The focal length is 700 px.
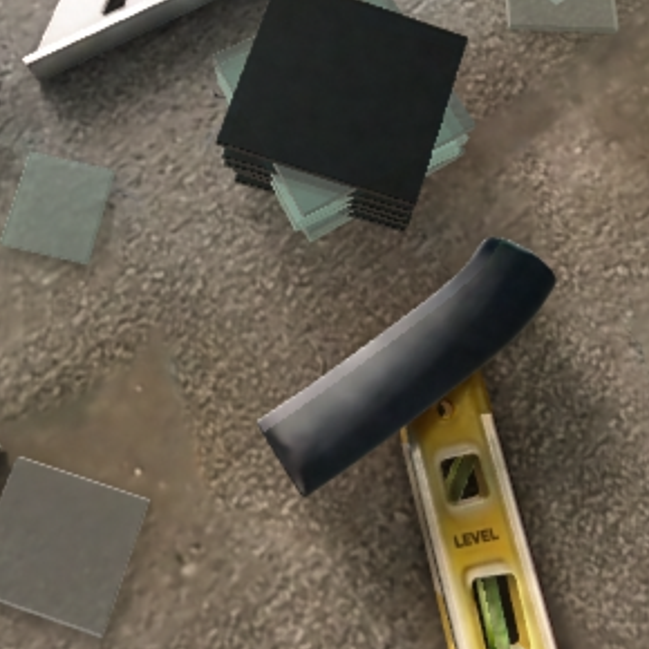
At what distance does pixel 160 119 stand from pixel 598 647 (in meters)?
0.33

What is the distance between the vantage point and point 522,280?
1.047 feet

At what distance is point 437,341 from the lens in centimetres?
31.2

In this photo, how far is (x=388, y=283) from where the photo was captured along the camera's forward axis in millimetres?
368

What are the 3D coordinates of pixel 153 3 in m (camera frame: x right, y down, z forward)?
(-0.094, -0.177, 0.358)

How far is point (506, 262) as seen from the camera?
1.053ft

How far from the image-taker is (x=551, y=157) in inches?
15.09

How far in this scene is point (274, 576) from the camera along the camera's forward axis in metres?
0.35

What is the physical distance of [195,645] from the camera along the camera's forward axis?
0.34 m

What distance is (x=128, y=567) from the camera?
343mm

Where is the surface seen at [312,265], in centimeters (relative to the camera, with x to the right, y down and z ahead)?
(-0.8, -3.3, 36.7)

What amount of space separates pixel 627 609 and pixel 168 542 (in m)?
0.21

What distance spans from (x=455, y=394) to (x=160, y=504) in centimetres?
15.0

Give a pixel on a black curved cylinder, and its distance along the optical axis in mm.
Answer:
[428, 347], 312 mm
